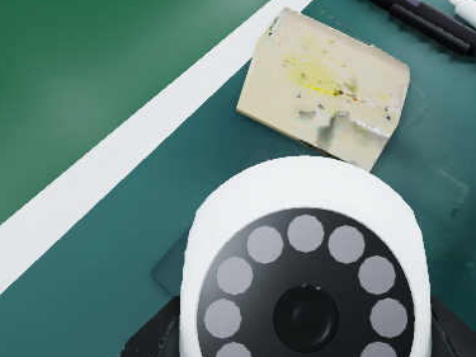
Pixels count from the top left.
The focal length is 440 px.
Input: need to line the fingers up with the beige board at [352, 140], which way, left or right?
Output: Compared with the jaws, the beige board at [352, 140] is off to the right.
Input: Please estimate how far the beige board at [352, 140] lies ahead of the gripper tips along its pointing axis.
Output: The approach-axis offset between the TCP and the beige board at [352, 140] is 0.281 meters.
